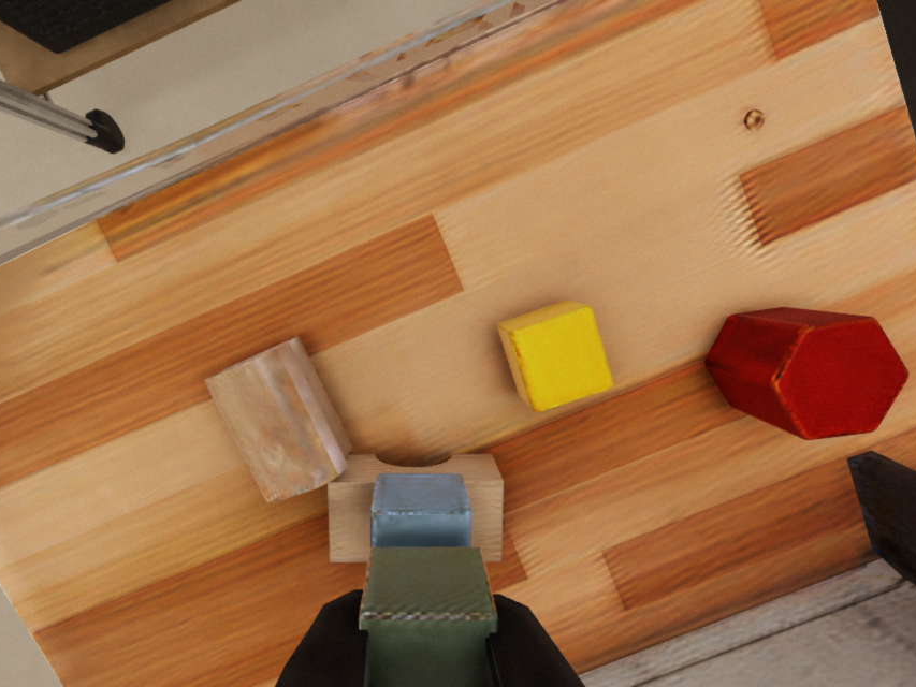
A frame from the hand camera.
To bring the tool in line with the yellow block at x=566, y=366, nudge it right.
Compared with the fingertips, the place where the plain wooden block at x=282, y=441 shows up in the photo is higher.
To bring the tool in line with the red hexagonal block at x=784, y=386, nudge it right.
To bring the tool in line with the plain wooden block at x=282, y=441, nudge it left.
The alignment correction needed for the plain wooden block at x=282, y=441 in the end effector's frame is 1.9 inches to the left and 1.2 inches up.
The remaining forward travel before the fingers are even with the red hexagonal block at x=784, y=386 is 1.7 inches.
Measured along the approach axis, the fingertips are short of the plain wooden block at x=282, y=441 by 2.1 inches.
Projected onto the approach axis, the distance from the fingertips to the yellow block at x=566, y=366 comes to 2.2 inches.
